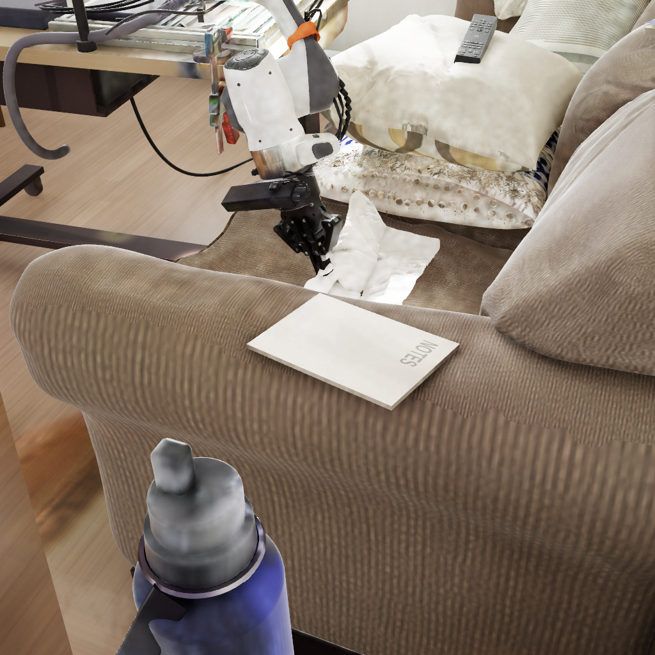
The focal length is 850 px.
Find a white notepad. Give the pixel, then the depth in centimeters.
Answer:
[367,368], 86.4 centimeters

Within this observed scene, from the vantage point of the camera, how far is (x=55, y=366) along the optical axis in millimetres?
1025

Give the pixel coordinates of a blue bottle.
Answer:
(222, 560)

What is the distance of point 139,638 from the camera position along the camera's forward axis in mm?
471

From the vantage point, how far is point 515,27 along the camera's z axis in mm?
2103

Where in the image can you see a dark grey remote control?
(472, 46)

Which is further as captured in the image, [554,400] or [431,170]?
[431,170]

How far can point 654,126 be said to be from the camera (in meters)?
1.023

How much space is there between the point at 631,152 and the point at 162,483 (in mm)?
766

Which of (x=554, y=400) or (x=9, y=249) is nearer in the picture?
(x=554, y=400)

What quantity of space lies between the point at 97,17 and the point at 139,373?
105.4 centimetres

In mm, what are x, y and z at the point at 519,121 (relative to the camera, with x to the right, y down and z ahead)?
(318, -341, 1402)

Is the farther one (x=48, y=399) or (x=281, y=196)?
(x=48, y=399)

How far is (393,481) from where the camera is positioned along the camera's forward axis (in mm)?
912

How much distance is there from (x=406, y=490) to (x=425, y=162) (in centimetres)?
81.0

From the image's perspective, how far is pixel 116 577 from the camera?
1560mm

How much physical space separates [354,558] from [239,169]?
1950 mm

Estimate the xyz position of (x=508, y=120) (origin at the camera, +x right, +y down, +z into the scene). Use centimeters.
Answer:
(30.0, -34.3, 140.3)

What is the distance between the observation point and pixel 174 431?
41.08 inches

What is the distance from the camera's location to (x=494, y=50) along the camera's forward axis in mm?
1507
